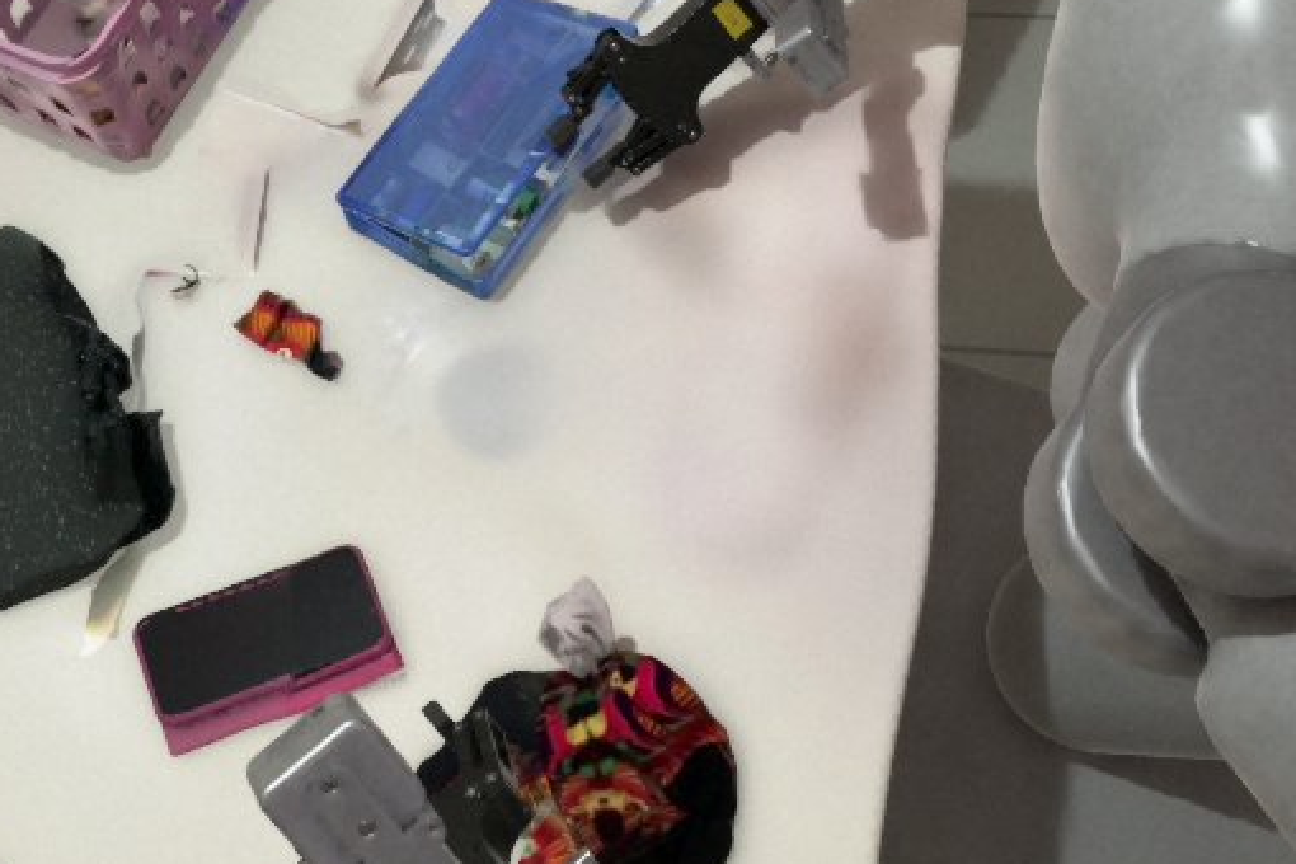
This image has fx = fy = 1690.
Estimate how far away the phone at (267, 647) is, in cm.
102.4
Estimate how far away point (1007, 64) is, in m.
2.030
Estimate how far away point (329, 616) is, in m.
1.026
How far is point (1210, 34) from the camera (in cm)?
56.7
